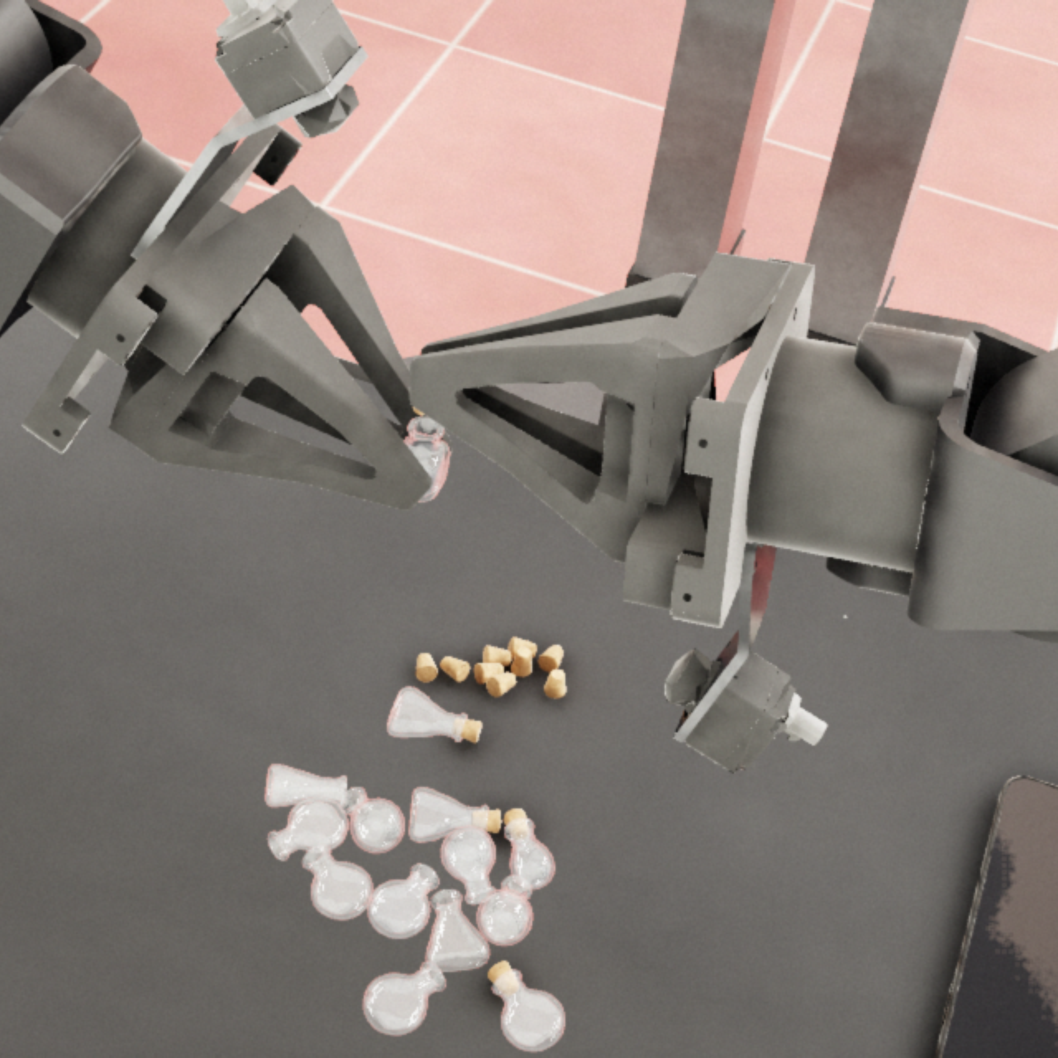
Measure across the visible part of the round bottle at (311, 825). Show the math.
Real size ≈ 2.7 cm
Edges: (268, 836), (346, 817)
Size in pixels = √((346 - 268)² + (836 - 817)²) = 80 px
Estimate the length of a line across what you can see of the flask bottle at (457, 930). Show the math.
Real size ≈ 2.6 cm
Edges: (457, 891), (457, 970)
Size in pixels = 970 - 891 = 79 px
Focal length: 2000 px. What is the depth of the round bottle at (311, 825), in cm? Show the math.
Depth = focal length · real size / size in pixels = 2000 · 2.7 / 80 = 67.5 cm
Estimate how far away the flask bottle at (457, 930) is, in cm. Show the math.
Depth = focal length · real size / size in pixels = 2000 · 2.6 / 79 = 65.8 cm
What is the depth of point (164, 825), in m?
0.66
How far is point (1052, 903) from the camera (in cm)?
68.1
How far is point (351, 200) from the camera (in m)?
2.19
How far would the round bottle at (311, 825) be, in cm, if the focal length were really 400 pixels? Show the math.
Depth = focal length · real size / size in pixels = 400 · 2.7 / 80 = 13.5 cm
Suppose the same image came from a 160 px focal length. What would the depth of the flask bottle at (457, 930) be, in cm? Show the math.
Depth = focal length · real size / size in pixels = 160 · 2.6 / 79 = 5.3 cm
